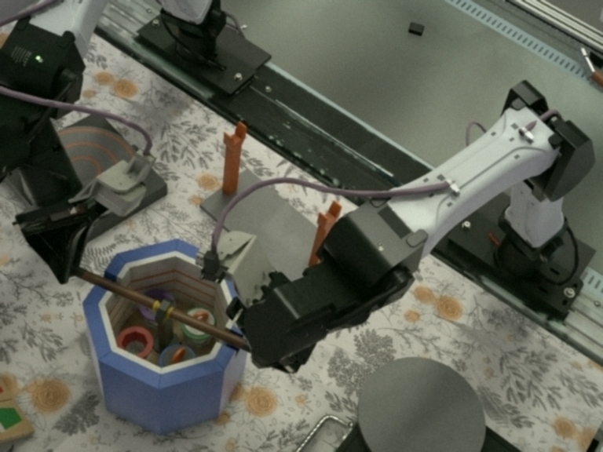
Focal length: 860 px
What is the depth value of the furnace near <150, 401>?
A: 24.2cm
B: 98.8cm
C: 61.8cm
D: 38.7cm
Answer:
B: 98.8cm
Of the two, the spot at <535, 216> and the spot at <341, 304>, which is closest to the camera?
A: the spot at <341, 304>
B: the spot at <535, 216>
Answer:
A: the spot at <341, 304>
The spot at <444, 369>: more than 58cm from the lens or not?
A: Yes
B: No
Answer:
A: Yes
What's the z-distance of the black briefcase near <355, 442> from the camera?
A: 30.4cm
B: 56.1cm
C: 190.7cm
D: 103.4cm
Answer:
D: 103.4cm
